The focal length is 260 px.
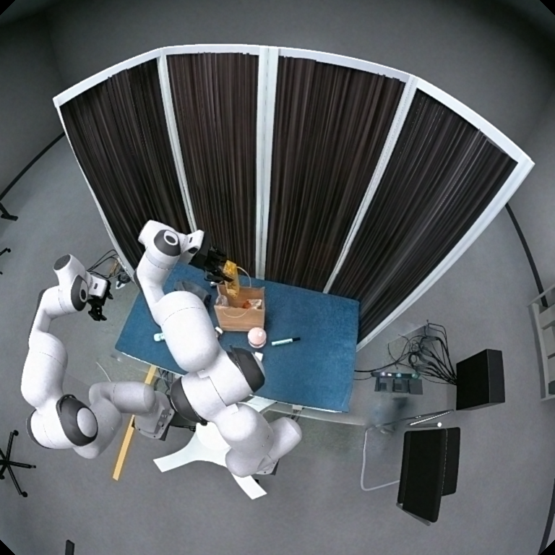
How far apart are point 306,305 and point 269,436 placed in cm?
83.7

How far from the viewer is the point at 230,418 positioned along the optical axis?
1.585 feet

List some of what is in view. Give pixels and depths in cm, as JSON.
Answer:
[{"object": "gold snack pack", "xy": [233, 272], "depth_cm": 87.2}]

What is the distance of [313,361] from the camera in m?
1.18

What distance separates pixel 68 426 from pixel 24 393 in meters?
0.13

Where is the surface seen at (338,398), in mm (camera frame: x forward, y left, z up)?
(1088, -278, -550)

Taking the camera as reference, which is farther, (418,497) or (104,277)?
(104,277)

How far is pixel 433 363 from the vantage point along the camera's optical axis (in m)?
1.87

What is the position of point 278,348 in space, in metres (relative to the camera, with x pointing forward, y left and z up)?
(1.203, -0.005, -0.334)

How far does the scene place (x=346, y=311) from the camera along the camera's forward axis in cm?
132.5

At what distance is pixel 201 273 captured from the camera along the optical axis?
4.573ft

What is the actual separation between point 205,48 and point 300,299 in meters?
1.21

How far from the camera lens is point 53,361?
0.42m

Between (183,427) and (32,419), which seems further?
(183,427)

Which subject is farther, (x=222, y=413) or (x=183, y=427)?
(x=183, y=427)

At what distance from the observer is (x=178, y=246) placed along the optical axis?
2.254 ft

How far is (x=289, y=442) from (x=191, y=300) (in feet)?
1.62

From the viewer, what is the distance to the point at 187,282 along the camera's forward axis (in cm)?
132.5
